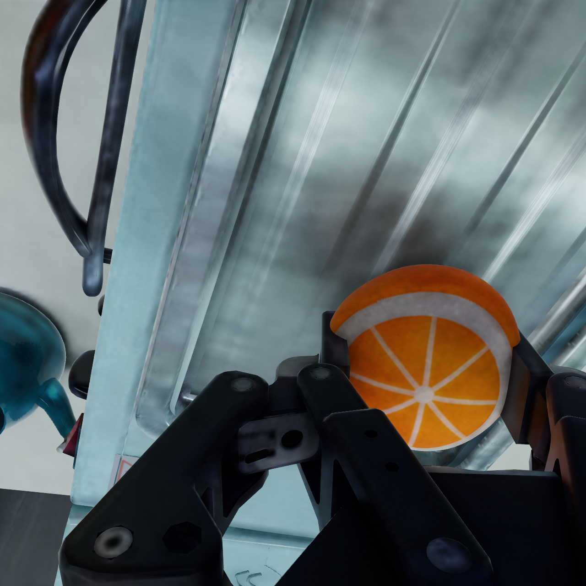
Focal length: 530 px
* **shallower of the spot at column 471, row 552 and the spot at column 544, row 393:** spot at column 471, row 552
* **the spot at column 415, row 448 depth estimate (inches):** 6.2
* **the spot at column 584, row 504 z-depth (inches):** 3.2
* **deeper of the spot at column 555, row 575 and the spot at column 337, row 284:** spot at column 337, row 284
* **the spot at column 527, row 330 depth (inches):** 7.9
